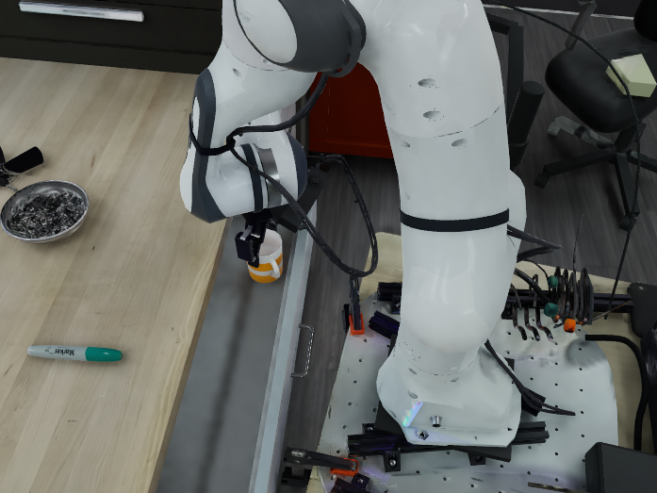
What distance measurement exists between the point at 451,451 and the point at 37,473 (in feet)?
1.90

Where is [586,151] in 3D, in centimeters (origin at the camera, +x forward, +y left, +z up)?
(261.5, -112.7, 41.5)

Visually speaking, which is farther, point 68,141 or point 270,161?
point 68,141

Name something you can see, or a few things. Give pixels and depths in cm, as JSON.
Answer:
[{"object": "chest drawer", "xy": [36, 10], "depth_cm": 129.1}, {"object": "marker", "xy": [65, 354], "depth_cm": 88.2}, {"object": "silver metal bowl", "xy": [52, 188], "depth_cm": 109.1}]

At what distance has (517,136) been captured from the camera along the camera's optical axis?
2.926 ft

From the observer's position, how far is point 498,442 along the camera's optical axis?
87.7 centimetres

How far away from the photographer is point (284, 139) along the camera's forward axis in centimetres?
86.4

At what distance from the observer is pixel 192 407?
40.13 inches

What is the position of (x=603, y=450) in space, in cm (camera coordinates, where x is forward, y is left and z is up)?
(85.7, -39.5, -29.2)

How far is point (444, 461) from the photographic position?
895 mm

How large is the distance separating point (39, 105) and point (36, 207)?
0.35 meters

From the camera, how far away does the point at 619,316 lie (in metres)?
1.09

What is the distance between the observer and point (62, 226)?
1.03 m

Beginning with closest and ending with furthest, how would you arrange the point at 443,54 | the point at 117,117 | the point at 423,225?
the point at 443,54
the point at 423,225
the point at 117,117

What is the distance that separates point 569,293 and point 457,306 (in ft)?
1.70

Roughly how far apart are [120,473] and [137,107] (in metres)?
0.80

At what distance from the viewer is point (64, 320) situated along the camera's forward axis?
37.04 inches

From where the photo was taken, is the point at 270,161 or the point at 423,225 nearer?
the point at 423,225
